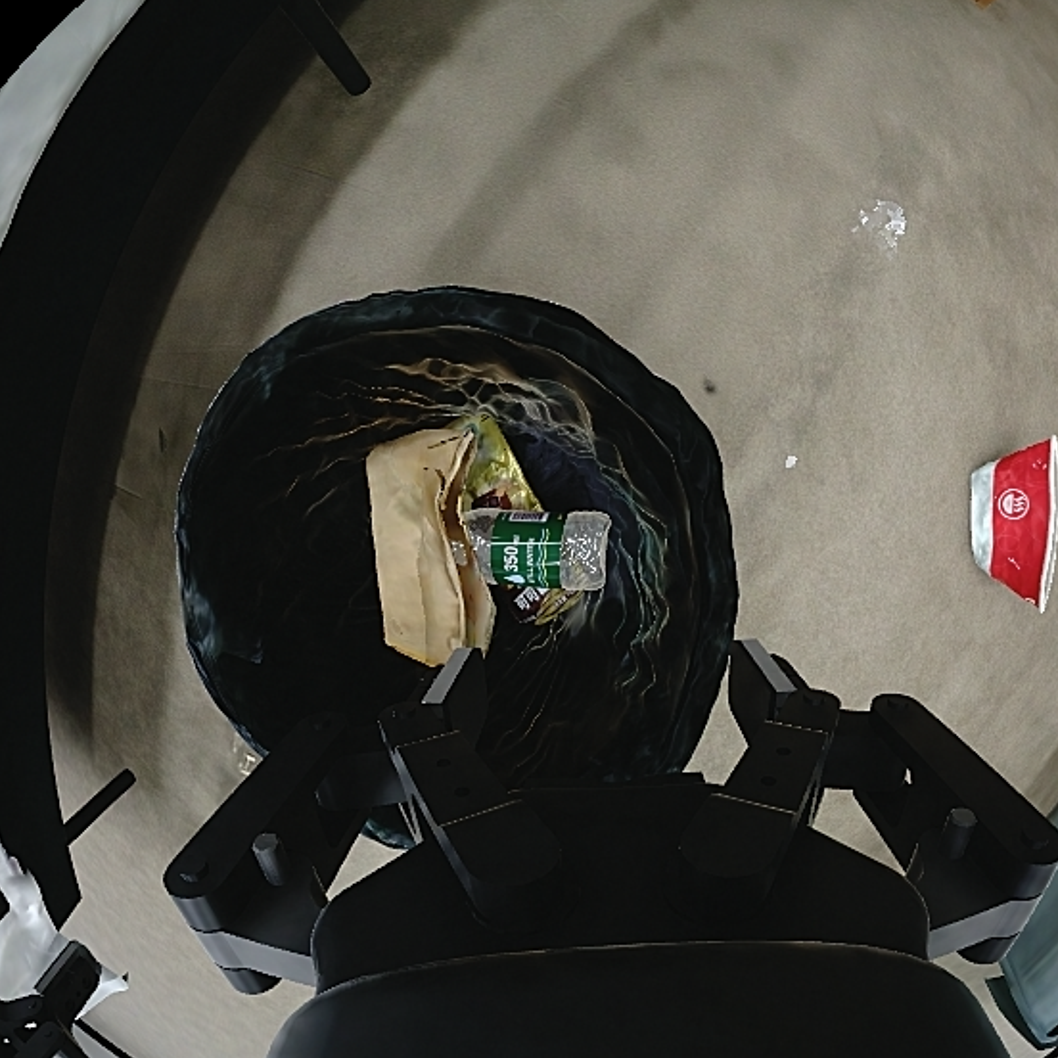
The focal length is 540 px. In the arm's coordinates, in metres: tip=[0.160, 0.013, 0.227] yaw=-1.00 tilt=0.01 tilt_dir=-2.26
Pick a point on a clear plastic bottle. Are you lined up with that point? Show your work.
Clear plastic bottle: at (535, 537)
Spot straight below the gripper: (599, 530)
Offset right in the picture: about -0.046 m
Offset up in the picture: about -0.004 m
Picture right, in the arm's axes = (cos(yaw), sin(yaw)) = (cos(-1.00), sin(-1.00)) = (0.540, -0.841)
Picture up, in the arm's axes = (-sin(yaw), cos(yaw)) = (0.841, 0.540)
Move = offset right * picture right + offset up * picture up = -0.046 * (0.540, -0.841) + (-0.004) * (0.841, 0.540) = (-0.028, 0.037) m
Goal = tip + move = (0.160, 0.013) + (-0.028, 0.037) = (0.132, 0.050) m
Distance to move = sqrt((-0.028)^2 + 0.037^2) = 0.046 m
Lined up (within 0.02 m)? 0.046 >= 0.02, so no
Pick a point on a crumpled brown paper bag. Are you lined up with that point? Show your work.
Crumpled brown paper bag: at (420, 581)
Spot straight below the gripper: (599, 530)
Offset right in the picture: about -0.123 m
Offset up in the picture: about -0.023 m
Picture right, in the arm's axes = (cos(yaw), sin(yaw)) = (cos(-1.00), sin(-1.00)) = (0.540, -0.841)
Picture up, in the arm's axes = (-sin(yaw), cos(yaw)) = (0.841, 0.540)
Move = offset right * picture right + offset up * picture up = -0.123 * (0.540, -0.841) + (-0.023) * (0.841, 0.540) = (-0.086, 0.091) m
Goal = tip + move = (0.160, 0.013) + (-0.086, 0.091) = (0.074, 0.104) m
Distance to move = sqrt((-0.086)^2 + 0.091^2) = 0.125 m
Lined up (within 0.02 m)? 0.125 >= 0.02, so no
